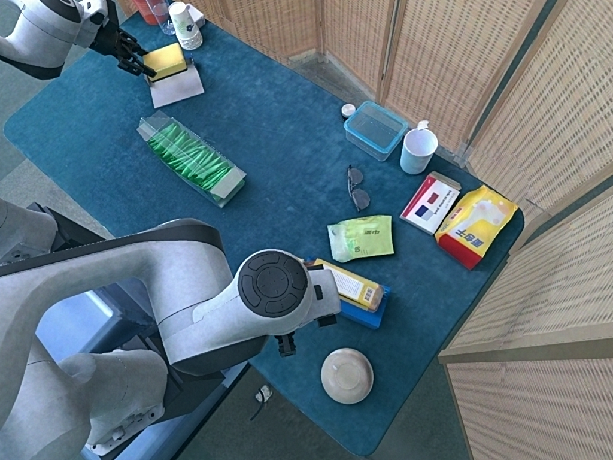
The estimated depth of the spot at pixel column 569, row 103 from the camera is one thousand forty-one millimetres.
A string stretched from the spot at pixel column 22, row 302 to the clear box near column 194, row 160 would measure five hundred ninety-six millimetres.
The clear box near column 194, row 160 has a depth from the camera of eight hundred forty millimetres.
